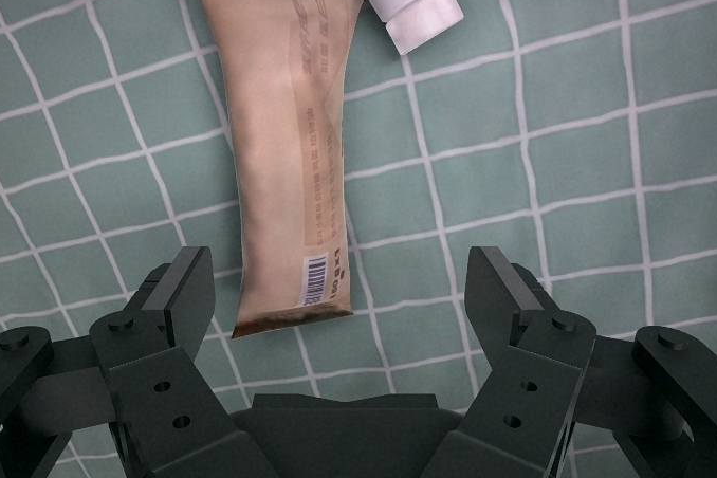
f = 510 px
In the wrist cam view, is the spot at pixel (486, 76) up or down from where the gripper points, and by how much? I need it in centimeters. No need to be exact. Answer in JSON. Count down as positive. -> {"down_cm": -4}
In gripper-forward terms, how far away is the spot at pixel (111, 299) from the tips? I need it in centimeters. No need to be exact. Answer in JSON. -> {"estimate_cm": 14}
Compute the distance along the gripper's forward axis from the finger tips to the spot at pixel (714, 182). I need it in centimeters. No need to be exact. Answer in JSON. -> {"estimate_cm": 9}
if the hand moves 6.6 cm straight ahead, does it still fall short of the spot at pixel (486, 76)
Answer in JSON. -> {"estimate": true}
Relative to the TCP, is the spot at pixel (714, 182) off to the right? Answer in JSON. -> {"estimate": true}
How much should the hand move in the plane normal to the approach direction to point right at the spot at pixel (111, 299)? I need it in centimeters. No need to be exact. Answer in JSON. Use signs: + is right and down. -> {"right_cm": -14, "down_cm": 9}
